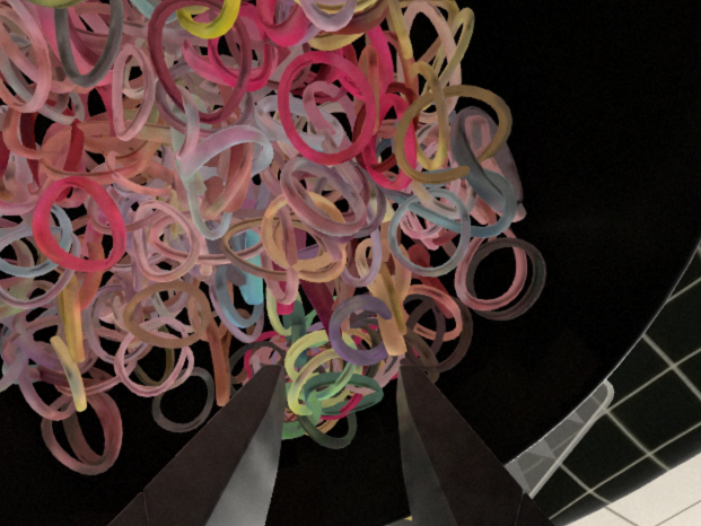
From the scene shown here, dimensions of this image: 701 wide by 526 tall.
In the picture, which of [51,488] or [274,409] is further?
[51,488]

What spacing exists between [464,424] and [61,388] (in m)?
0.106

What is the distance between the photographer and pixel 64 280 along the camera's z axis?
9.1 centimetres

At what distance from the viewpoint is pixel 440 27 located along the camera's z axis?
79 mm

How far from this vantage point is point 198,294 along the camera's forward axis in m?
0.095

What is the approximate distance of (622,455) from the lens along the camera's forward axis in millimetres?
191

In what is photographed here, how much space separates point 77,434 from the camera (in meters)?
0.112

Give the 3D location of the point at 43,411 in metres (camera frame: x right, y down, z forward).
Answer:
(-0.082, 0.039, 0.103)

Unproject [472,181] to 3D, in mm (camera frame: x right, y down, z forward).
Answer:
(26, -17, 82)

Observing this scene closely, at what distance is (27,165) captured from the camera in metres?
0.095

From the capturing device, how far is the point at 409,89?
8.5 cm

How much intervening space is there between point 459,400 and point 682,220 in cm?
6.5

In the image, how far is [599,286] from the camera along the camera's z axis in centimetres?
7.6

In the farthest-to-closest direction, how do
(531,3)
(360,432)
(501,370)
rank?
(360,432)
(501,370)
(531,3)

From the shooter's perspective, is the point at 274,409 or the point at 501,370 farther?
the point at 501,370

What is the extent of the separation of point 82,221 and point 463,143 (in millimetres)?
108

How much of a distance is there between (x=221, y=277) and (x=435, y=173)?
65 mm
